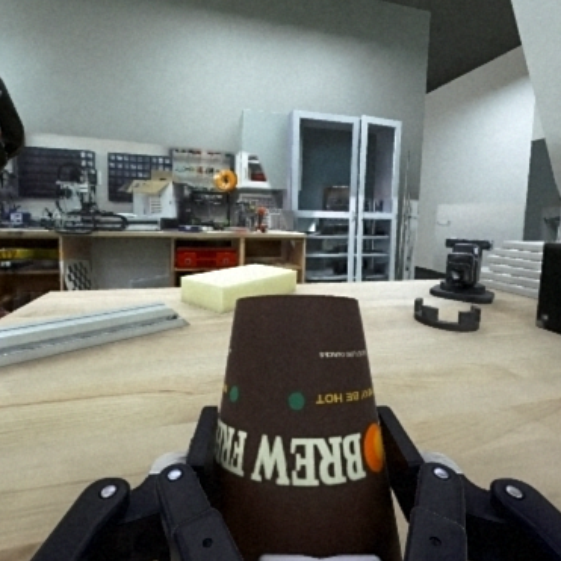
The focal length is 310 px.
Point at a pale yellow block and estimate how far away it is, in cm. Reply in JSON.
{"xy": [215, 285], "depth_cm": 58.2}
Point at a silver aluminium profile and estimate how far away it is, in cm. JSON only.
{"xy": [111, 325], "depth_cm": 43.3}
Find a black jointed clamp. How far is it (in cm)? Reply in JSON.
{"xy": [464, 282], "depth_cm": 69.4}
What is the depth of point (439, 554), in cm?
7.0
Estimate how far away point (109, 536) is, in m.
0.09
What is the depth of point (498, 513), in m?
0.09
